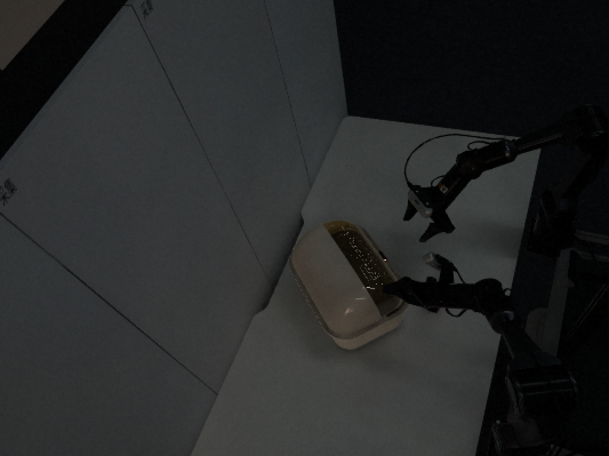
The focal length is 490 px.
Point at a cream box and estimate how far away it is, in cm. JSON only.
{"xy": [355, 298], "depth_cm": 127.4}
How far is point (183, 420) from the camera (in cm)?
132.9
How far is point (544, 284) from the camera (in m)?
2.15
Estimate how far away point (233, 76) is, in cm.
116.9
